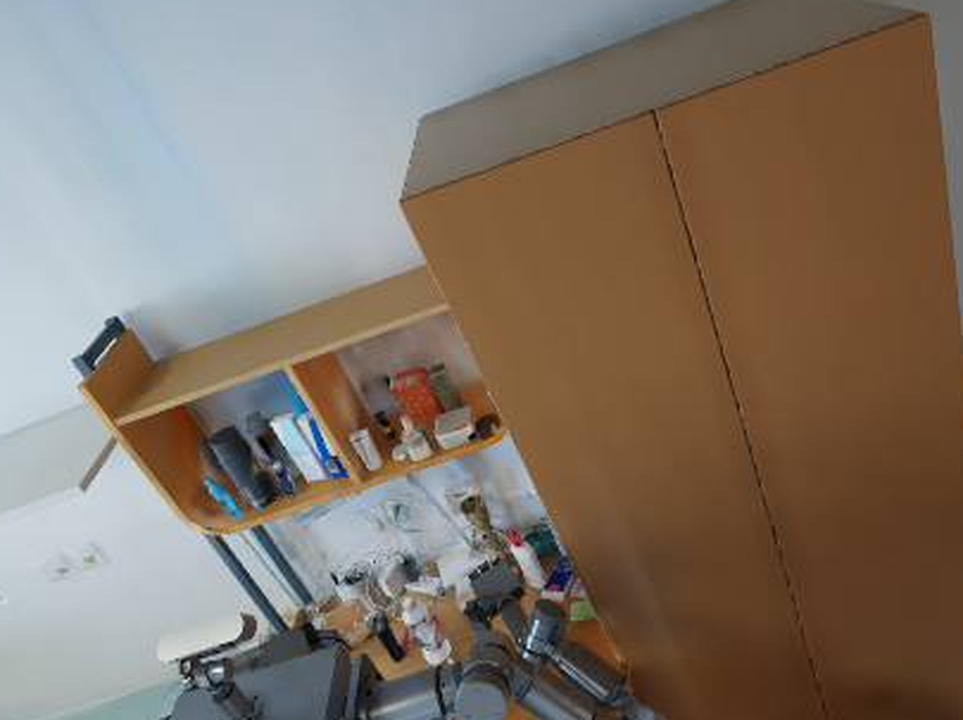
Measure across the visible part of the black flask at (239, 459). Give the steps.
Real size ≈ 22.0 cm
Opposite edges: (219, 430), (270, 505)
Size in pixels = sqrt((270 - 219)^2 + (505 - 430)^2) = 91 px
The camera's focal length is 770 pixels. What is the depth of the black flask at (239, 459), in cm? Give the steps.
Distance from the camera = focal length * real size / size in pixels = 770 * 22.0 / 91 = 186.2 cm
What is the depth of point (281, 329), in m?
1.78
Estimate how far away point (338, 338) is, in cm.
162.4
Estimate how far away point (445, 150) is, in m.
1.36
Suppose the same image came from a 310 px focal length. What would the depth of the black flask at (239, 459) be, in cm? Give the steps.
Distance from the camera = focal length * real size / size in pixels = 310 * 22.0 / 91 = 74.9 cm
